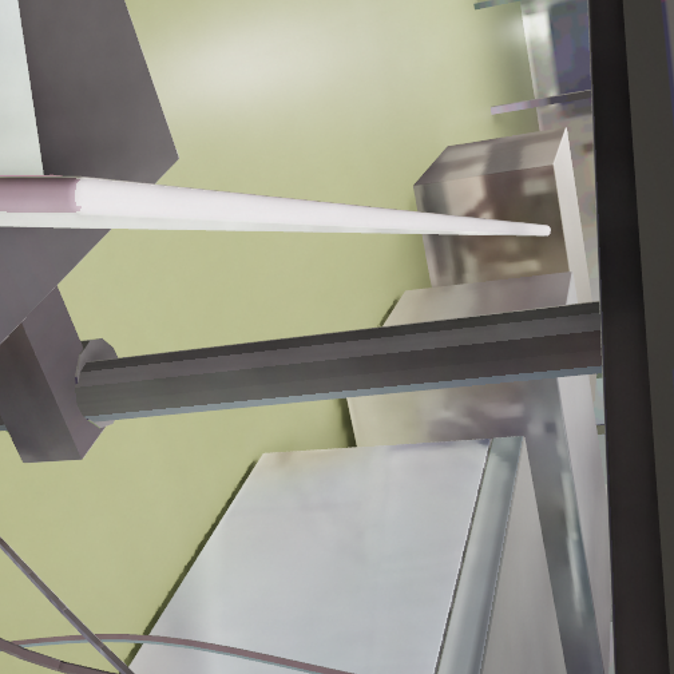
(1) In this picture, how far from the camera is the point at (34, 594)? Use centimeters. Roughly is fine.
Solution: 197 cm
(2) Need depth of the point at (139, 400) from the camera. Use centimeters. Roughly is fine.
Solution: 57 cm
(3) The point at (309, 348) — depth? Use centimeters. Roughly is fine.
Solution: 54 cm
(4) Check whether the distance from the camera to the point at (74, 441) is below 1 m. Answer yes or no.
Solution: Yes
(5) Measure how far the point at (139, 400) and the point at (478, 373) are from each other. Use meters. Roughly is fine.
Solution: 0.18 m
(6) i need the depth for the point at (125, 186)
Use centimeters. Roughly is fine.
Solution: 13 cm
